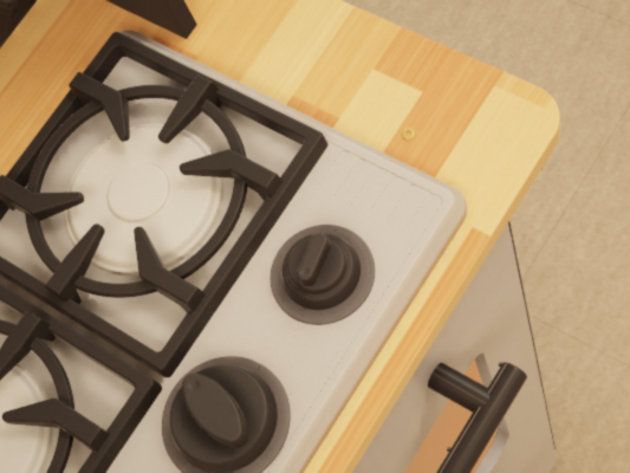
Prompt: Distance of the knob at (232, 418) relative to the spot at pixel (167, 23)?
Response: The estimated distance from the knob at (232, 418) to the spot at pixel (167, 23) is 22.6cm.

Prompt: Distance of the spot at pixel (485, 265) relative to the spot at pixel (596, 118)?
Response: The estimated distance from the spot at pixel (485, 265) to the spot at pixel (596, 118) is 60.9cm.

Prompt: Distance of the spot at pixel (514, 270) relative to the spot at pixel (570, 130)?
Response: The estimated distance from the spot at pixel (514, 270) to the spot at pixel (570, 130) is 55.0cm.

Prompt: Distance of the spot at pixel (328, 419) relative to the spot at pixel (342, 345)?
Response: The estimated distance from the spot at pixel (328, 419) to the spot at pixel (342, 345) is 3.3cm.

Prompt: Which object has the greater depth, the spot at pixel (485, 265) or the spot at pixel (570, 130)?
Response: Between the spot at pixel (485, 265) and the spot at pixel (570, 130), the greater distance from the camera belongs to the spot at pixel (570, 130).

